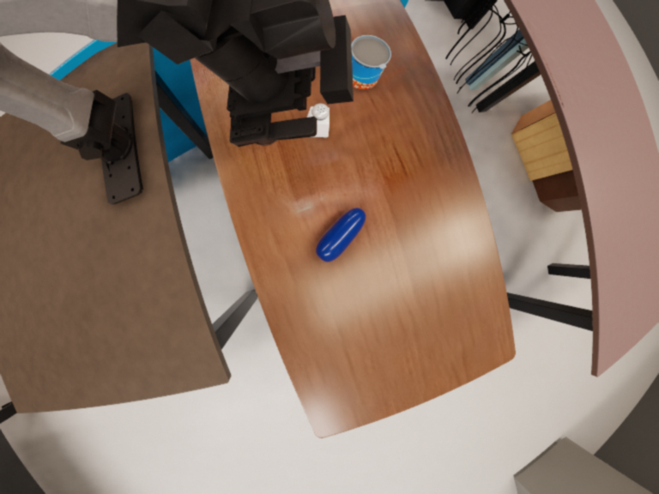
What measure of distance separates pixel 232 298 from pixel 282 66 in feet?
3.574

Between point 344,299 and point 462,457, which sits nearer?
point 344,299

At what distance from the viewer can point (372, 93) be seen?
1.712 feet

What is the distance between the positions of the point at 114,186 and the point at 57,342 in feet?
1.128

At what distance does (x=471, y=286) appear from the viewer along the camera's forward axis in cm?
54.4

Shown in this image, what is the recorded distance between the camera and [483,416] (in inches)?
53.41

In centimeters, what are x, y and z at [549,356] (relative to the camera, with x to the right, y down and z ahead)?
(125.4, 62.3, 140.3)

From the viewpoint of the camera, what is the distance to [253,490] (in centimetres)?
122.6

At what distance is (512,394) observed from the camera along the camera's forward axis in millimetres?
1376

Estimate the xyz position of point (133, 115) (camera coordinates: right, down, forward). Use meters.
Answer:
(-0.357, -0.240, 0.458)

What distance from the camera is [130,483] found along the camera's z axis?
1.147m

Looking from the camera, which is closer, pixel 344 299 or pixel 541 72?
pixel 344 299

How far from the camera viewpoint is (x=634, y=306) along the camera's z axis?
0.616 metres

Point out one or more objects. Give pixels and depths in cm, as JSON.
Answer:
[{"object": "soup can", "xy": [366, 54], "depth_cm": 44.0}]

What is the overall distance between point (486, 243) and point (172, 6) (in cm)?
58.9

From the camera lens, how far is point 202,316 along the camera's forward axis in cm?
47.5

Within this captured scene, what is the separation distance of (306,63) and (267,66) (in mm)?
37

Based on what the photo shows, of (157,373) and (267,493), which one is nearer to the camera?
(157,373)
